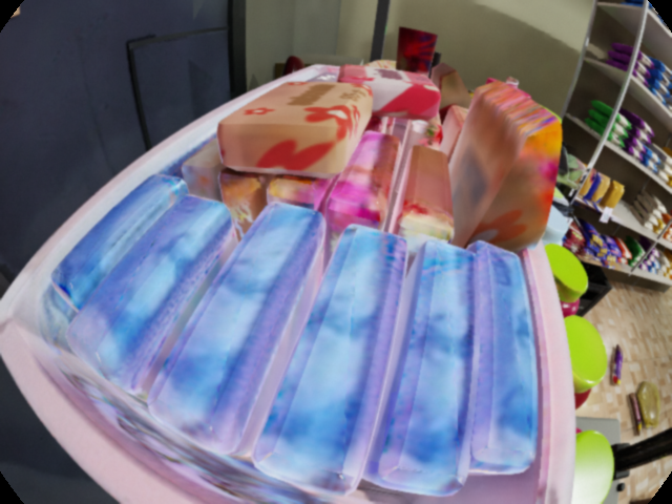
- front-most of the beige soap bar near (x=277, y=127), the blue soap bar near (x=328, y=458): blue soap bar
- the spot at pixel (x=62, y=123) depth value (inches): 5
- larger camera distance the spot at pixel (x=163, y=348) or the spot at pixel (x=125, y=22): spot at pixel (x=125, y=22)
- distant one of the spot at pixel (x=210, y=483), the spot at pixel (x=313, y=162): spot at pixel (x=313, y=162)
- the spot at pixel (x=436, y=285) depth estimate (inches): 3
- sensor-to-spot at pixel (x=243, y=128) distance (inches): 4
